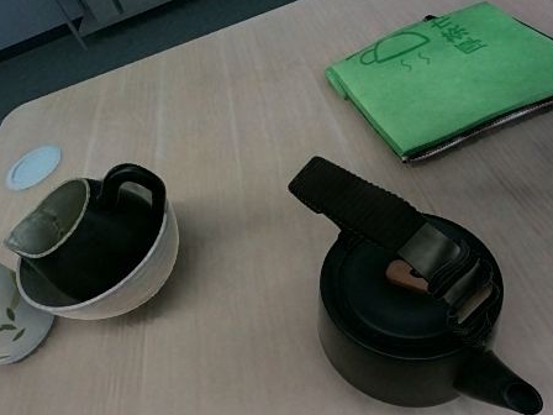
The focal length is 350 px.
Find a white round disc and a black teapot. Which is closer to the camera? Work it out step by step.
White round disc: pixel (43, 162), depth ≈ 43.3 cm
Black teapot: pixel (469, 274), depth ≈ 9.2 cm
Depths: 9.2 < 43.3
Closer: black teapot
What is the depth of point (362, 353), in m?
0.155
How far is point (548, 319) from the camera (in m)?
0.196
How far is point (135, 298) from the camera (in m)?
0.231
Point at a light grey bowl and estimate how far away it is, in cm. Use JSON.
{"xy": [135, 295], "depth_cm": 22.9}
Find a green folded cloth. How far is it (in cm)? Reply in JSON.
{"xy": [484, 72], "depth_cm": 29.5}
